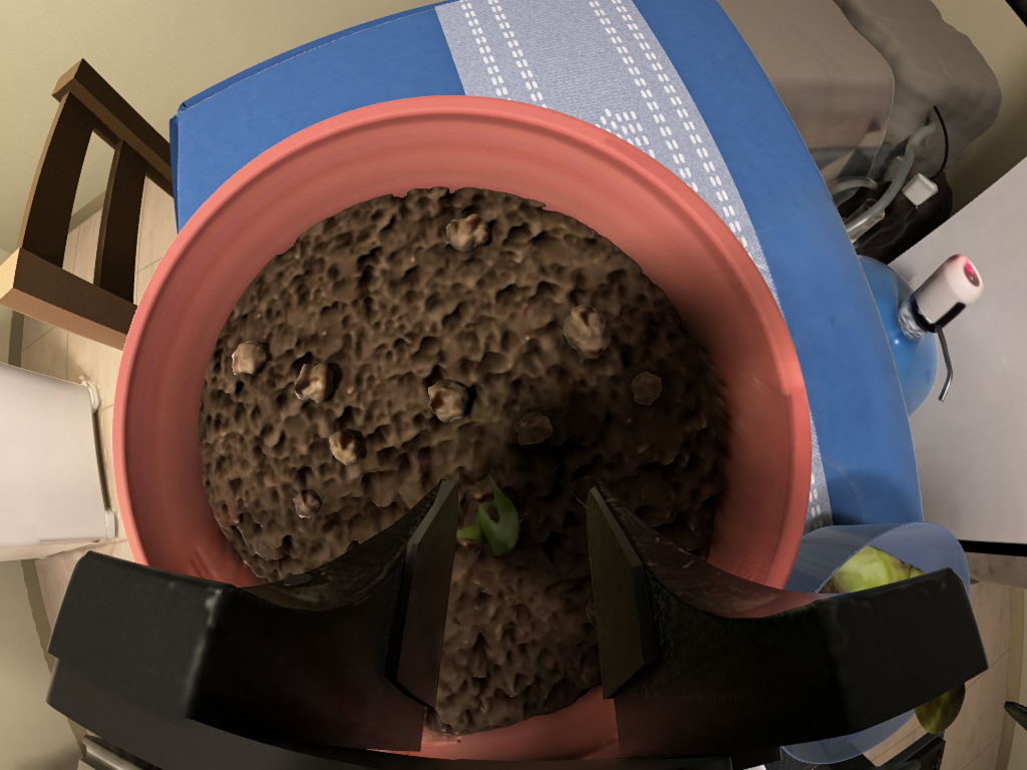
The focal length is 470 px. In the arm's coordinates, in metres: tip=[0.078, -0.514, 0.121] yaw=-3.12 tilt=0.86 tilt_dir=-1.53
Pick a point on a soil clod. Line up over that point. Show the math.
Soil clod: at (594, 338)
Where the gripper would land: (521, 457)
Gap right in the image ~ 0.031 m
Gap up in the image ~ 0.053 m
Image right, in the arm's axes = (cos(yaw), sin(yaw)) = (cos(-3.12), sin(-3.12)) = (-1.000, -0.022)
Image up, in the arm's axes = (-sin(yaw), cos(yaw)) = (0.022, -1.000)
Move = gap right * image right + gap up * image up = 0.031 * (-1.000, -0.022) + 0.053 * (0.022, -1.000) = (-0.030, -0.054) m
New position = tip + move = (0.078, -0.514) + (-0.030, -0.054) = (0.048, -0.568) m
Distance to move = sqrt((-0.030)**2 + (-0.054)**2) = 0.062 m
Lined up before the move (within 0.02 m)? 0.062 >= 0.02, so no
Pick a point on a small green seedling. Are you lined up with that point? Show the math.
Small green seedling: at (508, 534)
Where the gripper would land: (521, 457)
Gap right in the image ~ -0.005 m
Gap up in the image ~ -0.034 m
Image right, in the arm's axes = (cos(yaw), sin(yaw)) = (cos(-3.12), sin(-3.12)) = (-1.000, -0.022)
Image up, in the arm's axes = (-sin(yaw), cos(yaw)) = (0.022, -1.000)
Move = gap right * image right + gap up * image up = -0.005 * (-1.000, -0.022) + (-0.034) * (0.022, -1.000) = (0.004, 0.034) m
New position = tip + move = (0.078, -0.514) + (0.004, 0.034) = (0.082, -0.480) m
Distance to move = sqrt(0.004**2 + 0.034**2) = 0.034 m
Lined up (within 0.02 m)? 0.034 >= 0.02, so no
